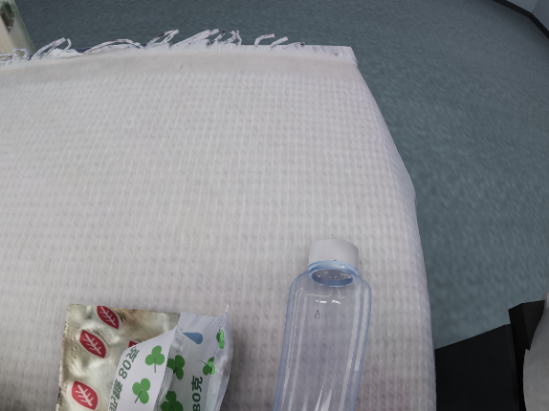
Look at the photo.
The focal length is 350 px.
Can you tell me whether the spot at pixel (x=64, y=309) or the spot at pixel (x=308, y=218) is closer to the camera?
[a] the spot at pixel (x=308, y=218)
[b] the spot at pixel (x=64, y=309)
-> [b] the spot at pixel (x=64, y=309)
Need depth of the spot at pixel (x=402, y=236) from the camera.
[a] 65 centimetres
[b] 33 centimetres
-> [b] 33 centimetres
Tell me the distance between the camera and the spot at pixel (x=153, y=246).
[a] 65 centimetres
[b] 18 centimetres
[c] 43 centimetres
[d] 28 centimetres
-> [d] 28 centimetres
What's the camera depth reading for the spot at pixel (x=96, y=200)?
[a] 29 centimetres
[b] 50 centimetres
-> [a] 29 centimetres
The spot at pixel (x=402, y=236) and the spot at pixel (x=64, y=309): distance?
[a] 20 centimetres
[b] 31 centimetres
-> [b] 31 centimetres
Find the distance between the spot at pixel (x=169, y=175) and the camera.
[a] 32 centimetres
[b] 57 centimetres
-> [a] 32 centimetres
